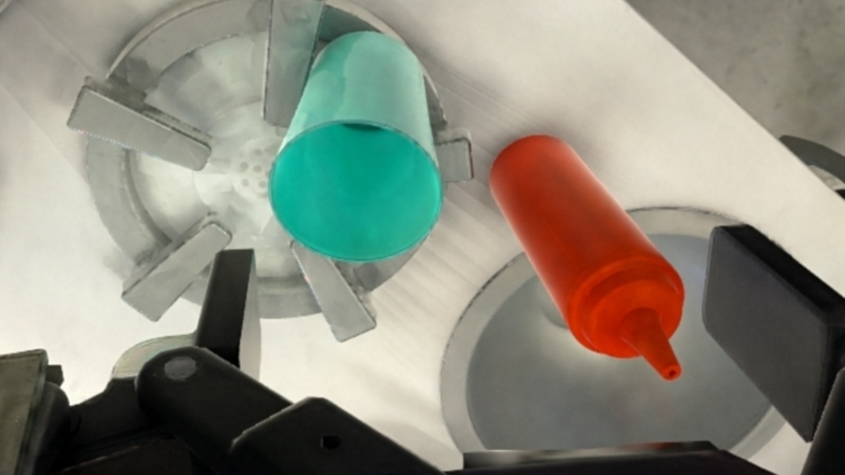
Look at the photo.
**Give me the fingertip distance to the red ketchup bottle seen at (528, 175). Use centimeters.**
13

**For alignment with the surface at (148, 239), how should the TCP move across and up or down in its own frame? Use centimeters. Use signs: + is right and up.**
-9, -6

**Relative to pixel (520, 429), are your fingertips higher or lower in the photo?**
higher

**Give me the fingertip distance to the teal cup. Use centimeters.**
11

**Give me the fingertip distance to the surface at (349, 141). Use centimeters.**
12

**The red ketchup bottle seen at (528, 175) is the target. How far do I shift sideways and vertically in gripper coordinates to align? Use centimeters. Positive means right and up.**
4, -3

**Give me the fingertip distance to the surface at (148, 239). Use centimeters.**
17

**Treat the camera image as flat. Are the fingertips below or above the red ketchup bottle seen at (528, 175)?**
below

